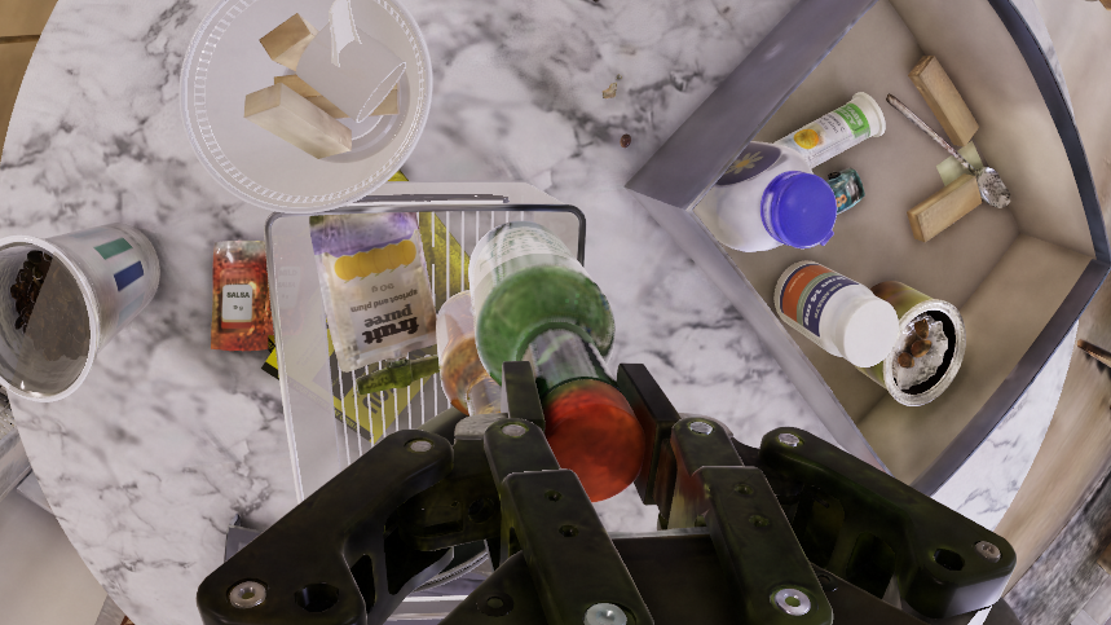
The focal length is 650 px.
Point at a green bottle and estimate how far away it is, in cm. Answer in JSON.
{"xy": [529, 291], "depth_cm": 20.4}
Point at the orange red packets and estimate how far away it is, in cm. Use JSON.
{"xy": [241, 320], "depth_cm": 42.4}
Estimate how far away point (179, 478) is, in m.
0.48
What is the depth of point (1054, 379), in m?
0.51
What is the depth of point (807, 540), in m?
0.12
